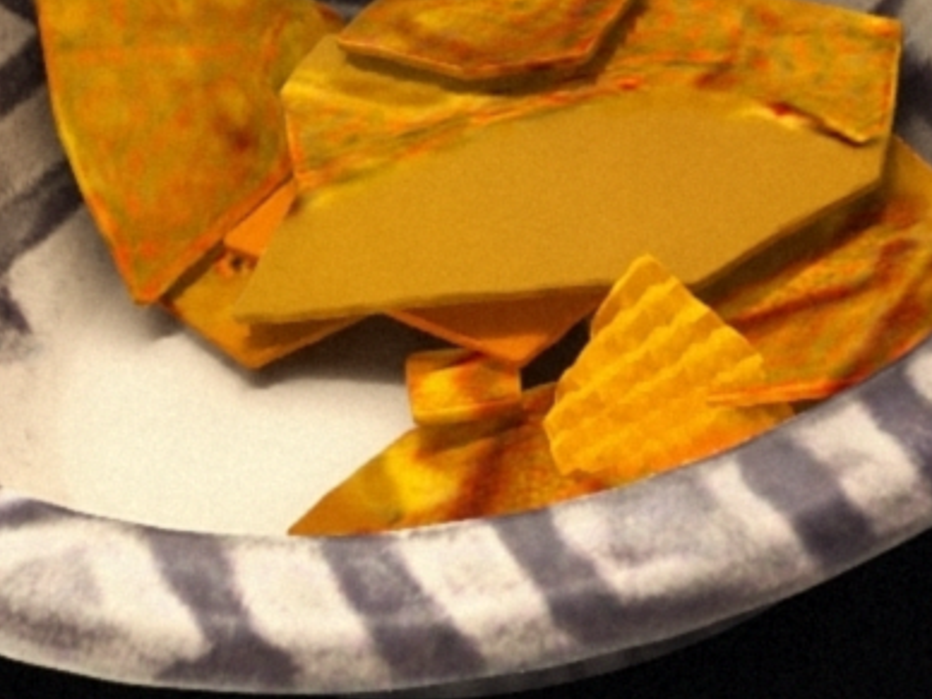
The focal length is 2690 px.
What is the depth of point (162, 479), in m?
0.279
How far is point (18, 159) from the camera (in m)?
0.302
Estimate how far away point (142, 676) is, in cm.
21.2
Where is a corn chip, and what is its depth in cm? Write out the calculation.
Location: (688, 344)
Edge pixels: (598, 470), (725, 324)
Size in the image = √((725 − 598)² + (470 − 324)²) = 194 px
True size ≈ 1.9 cm
Distance = focal length × true size / size in the image = 2690 × 1.9 / 194 = 26.3 cm
